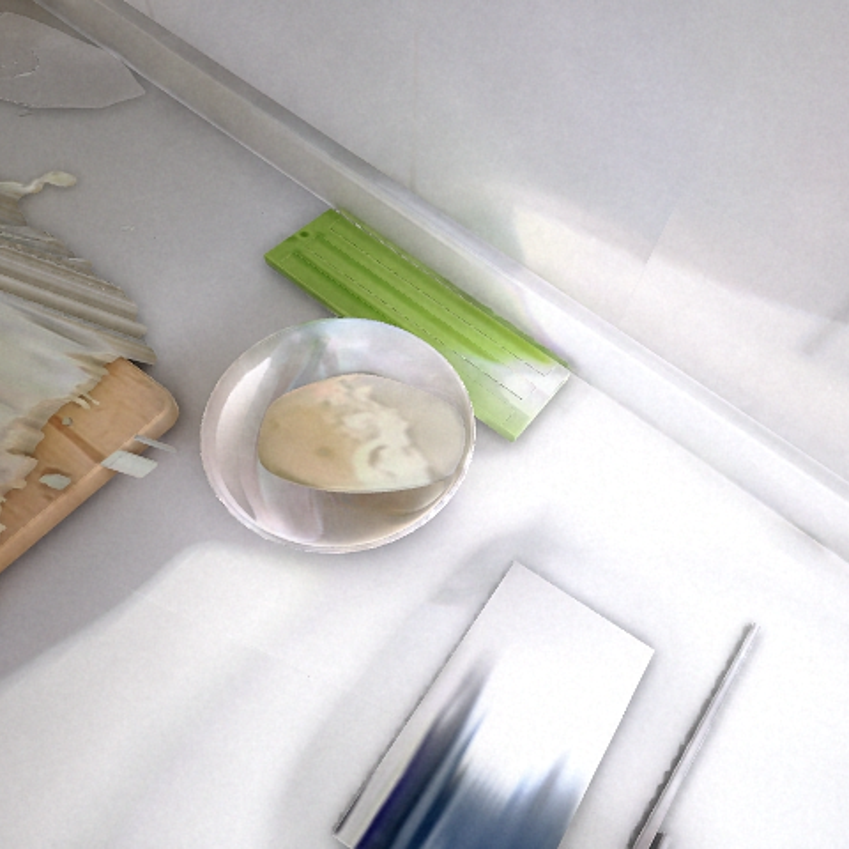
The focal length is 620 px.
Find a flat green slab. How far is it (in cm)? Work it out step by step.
Location: (351, 275)
Edge pixels: (299, 231), (542, 408)
Size in pixels = √((542 − 299)² + (408 − 231)²) = 301 px
Real size ≈ 24.5 cm
Distance from the camera = focal length × real size ÷ size in pixels = 620 × 24.5 ÷ 301 = 50.5 cm
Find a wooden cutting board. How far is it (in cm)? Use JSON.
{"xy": [30, 510], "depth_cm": 36.3}
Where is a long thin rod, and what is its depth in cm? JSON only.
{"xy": [641, 841], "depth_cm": 33.4}
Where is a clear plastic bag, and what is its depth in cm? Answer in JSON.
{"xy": [62, 61], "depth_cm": 56.2}
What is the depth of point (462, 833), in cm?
32.6
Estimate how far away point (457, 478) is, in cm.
36.5
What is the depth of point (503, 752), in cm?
34.7
